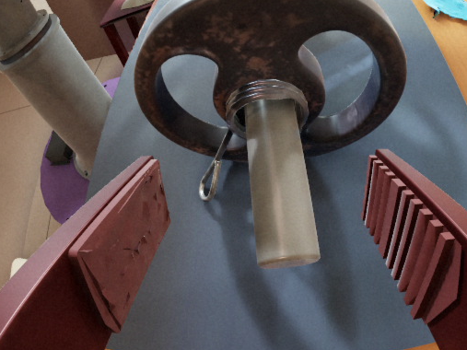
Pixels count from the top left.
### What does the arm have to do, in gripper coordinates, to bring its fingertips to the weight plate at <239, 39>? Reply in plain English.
The fingertips will meet the weight plate at <239, 39> after a gripper-frame move of 1.0cm left, 4.4cm up and 4.9cm forward.

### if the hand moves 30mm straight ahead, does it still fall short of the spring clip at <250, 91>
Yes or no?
Yes.

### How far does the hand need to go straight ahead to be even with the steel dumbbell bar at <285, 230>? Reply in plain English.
Measured along the approach axis, the fingertips are short of the steel dumbbell bar at <285, 230> by 1.9cm.

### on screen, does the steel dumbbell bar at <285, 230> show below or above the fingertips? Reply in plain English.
In the photo, the steel dumbbell bar at <285, 230> is below the fingertips.

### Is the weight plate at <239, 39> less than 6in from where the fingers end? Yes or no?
Yes.

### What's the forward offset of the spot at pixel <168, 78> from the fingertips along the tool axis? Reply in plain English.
Along where the gripper points, the separation between its tips and the spot at pixel <168, 78> is 20.9cm.

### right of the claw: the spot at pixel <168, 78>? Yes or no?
No.

